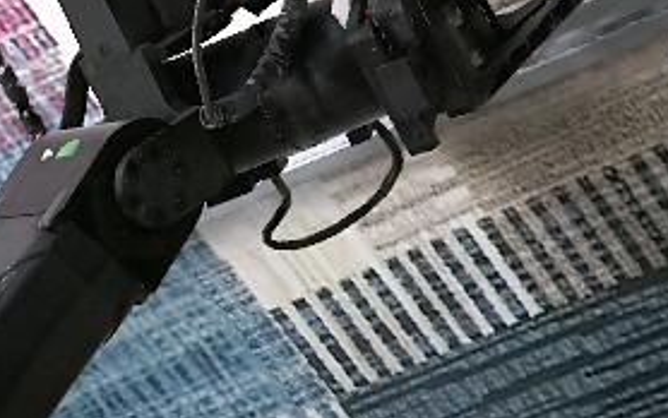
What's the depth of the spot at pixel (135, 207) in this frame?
1.57 m
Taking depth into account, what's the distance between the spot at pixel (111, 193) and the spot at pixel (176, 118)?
0.05 m
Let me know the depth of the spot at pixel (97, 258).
1.57 m
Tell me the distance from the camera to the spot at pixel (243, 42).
1.63 m
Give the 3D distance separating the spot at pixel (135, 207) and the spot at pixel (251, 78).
0.07 m
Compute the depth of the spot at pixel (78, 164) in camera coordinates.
1.58 m
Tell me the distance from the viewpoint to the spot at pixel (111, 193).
1.57 m
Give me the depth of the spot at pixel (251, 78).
1.58 m
